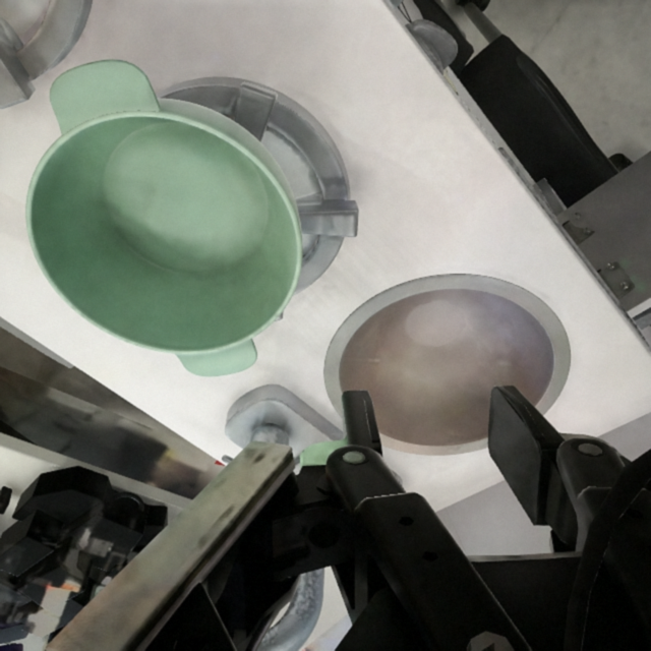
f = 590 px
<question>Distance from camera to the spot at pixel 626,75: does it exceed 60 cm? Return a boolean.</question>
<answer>true</answer>
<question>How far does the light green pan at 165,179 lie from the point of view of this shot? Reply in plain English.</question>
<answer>28.7 cm from the camera.</answer>
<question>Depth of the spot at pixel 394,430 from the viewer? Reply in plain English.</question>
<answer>About 45.0 cm from the camera.</answer>
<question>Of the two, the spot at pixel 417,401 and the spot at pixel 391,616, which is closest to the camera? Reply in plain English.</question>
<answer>The spot at pixel 391,616, by the look of it.</answer>
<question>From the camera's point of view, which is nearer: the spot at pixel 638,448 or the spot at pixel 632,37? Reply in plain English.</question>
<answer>The spot at pixel 638,448 is the nearer one.</answer>
